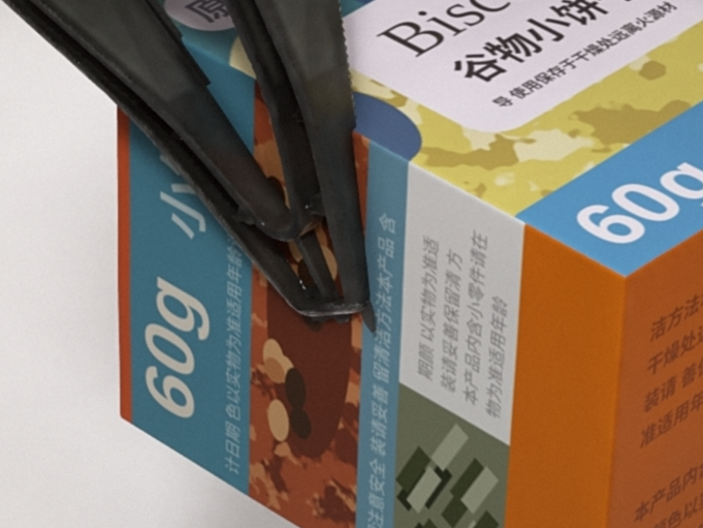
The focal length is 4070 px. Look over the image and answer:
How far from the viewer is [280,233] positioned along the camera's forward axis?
1.802 ft

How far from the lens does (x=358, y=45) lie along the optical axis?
55.4 centimetres

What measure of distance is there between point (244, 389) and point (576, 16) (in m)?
0.07

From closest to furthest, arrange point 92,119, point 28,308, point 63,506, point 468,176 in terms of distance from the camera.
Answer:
1. point 468,176
2. point 63,506
3. point 28,308
4. point 92,119

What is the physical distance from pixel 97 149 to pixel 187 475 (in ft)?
0.33

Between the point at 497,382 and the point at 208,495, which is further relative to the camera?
the point at 208,495

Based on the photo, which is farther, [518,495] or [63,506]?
[63,506]

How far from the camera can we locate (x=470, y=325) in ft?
1.76

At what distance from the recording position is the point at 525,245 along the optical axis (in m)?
0.52

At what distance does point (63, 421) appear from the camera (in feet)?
2.38

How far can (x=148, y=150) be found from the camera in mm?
570

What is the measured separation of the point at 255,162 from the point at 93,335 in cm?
19.5

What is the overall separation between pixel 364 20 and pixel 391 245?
3.6 centimetres

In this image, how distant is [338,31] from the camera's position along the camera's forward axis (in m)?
0.53

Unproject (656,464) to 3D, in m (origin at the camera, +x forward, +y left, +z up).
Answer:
(0.538, -0.040, -0.026)

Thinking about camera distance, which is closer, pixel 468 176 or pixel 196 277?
pixel 468 176

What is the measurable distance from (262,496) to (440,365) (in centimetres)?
5.2

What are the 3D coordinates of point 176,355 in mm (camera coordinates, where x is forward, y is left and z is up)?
(586, 25, -13)

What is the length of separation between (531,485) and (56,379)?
0.678ft

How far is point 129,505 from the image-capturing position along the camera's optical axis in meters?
0.70

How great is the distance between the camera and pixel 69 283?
2.482 ft

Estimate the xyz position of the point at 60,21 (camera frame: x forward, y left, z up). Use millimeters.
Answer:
(548, 39, 33)

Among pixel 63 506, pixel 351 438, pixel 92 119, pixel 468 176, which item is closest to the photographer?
pixel 468 176
